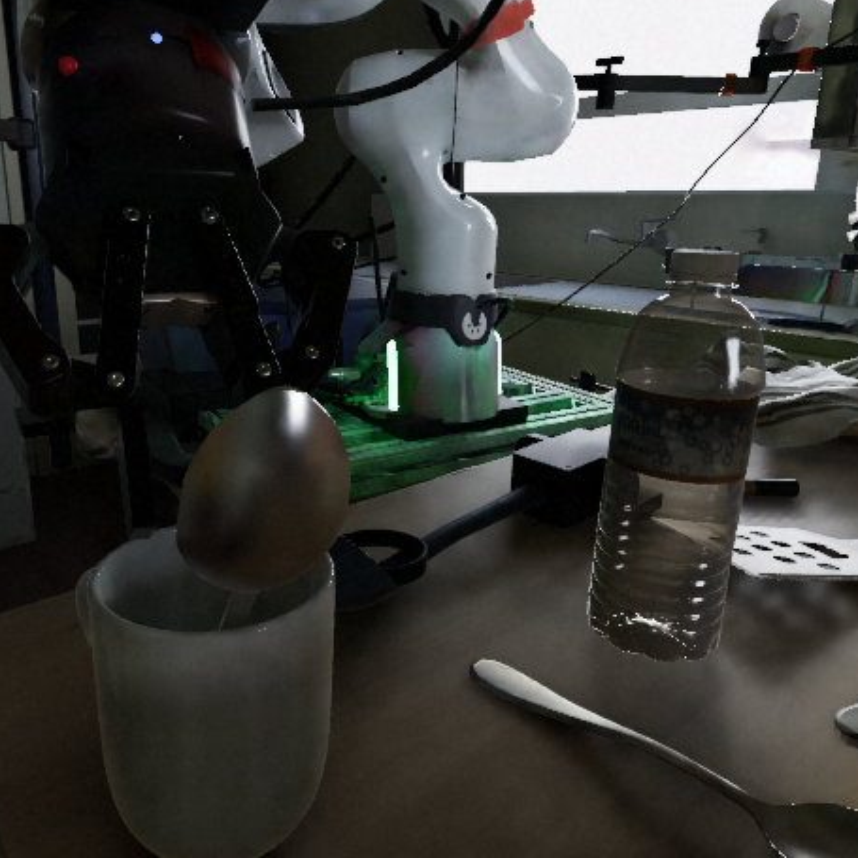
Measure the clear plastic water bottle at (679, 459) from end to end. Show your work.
True size: about 18.0 cm
Edge pixels: (656, 661), (701, 283)
Size in the image = sqrt((701 - 656)^2 + (661 - 283)^2) = 381 px
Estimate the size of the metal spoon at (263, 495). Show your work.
True size: about 5.0 cm
Edge pixels: (186, 562), (339, 431)
Size in the image = sqrt((339 - 186)^2 + (562 - 431)^2) = 201 px
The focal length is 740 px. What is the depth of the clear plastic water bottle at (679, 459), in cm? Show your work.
Depth = focal length * true size / size in the image = 740 * 18.0 / 381 = 35.0 cm
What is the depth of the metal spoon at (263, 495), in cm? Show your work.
Depth = focal length * true size / size in the image = 740 * 5.0 / 201 = 18.4 cm
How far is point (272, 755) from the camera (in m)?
0.23
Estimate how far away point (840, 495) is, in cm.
58.2
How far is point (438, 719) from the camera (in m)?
0.33
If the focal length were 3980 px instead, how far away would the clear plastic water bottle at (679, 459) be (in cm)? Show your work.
Depth = focal length * true size / size in the image = 3980 * 18.0 / 381 = 188.0 cm
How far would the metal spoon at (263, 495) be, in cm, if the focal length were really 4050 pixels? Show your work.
Depth = focal length * true size / size in the image = 4050 * 5.0 / 201 = 100.7 cm
